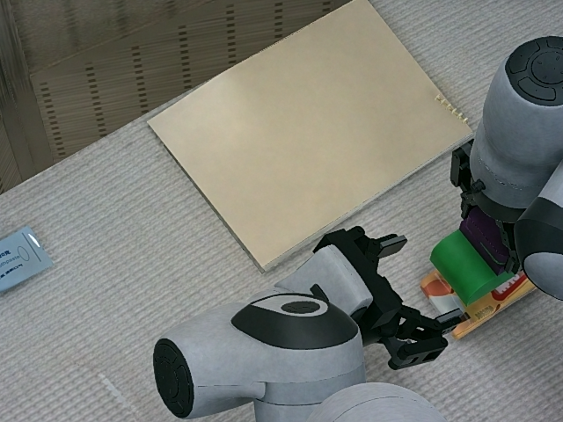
How much distance separates the camera from the green block seen at (469,279)? Round it.
Answer: 1.6 m
So how far away from us is the point at (330,41) in this picture? Round it.
Answer: 1.8 m
what depth is the point at (236,102) at
Round it.
Answer: 1.8 m
the depth at the point at (395,45)? Round it.
Answer: 1.8 m
What's the depth of the point at (464,213) in this frame? Round it.
Answer: 1.6 m
Checking: how far is the point at (123,190) from my camera right now? Round it.
Answer: 1.8 m
